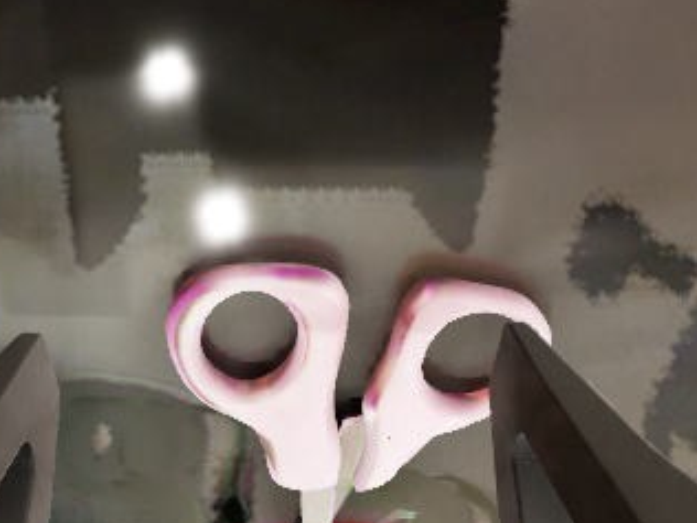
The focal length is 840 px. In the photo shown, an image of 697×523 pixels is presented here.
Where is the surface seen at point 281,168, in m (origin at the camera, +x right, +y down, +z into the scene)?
(-0.009, -0.013, 0.113)

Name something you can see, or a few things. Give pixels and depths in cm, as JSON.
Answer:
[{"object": "pink handled scissors", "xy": [296, 449], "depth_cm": 13.8}]

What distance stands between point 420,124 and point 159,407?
0.221 feet

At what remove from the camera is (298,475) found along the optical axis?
14.3 centimetres

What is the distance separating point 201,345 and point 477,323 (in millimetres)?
44

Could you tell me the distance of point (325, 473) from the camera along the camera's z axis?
14.2cm

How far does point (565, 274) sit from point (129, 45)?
0.073 meters

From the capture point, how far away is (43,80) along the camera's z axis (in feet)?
0.337

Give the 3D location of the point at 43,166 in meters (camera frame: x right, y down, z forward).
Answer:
(-0.042, -0.013, 0.110)

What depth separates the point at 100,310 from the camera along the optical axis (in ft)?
0.415

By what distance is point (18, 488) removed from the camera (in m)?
0.100

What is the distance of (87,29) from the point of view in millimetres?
99

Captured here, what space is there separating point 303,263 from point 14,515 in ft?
0.179

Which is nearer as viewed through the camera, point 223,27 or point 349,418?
point 223,27

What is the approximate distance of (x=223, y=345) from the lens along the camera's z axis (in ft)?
0.434

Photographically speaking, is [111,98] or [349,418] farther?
[349,418]

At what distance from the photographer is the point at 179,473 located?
0.151m
